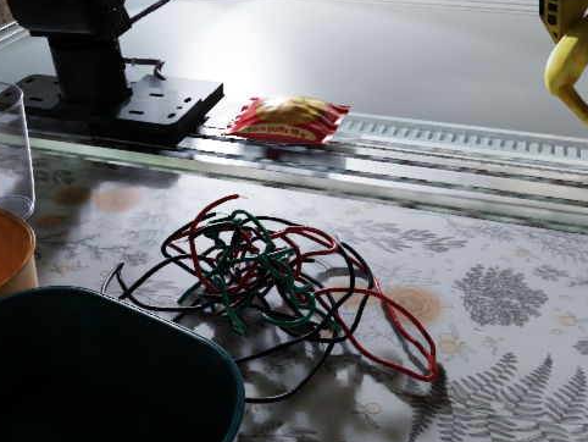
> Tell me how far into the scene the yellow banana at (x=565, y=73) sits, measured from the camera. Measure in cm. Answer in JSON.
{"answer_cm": 59.7}
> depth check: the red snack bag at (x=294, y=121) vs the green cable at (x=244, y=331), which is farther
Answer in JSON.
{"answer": "red snack bag"}
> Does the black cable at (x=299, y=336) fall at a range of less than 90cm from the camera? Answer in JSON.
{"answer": true}
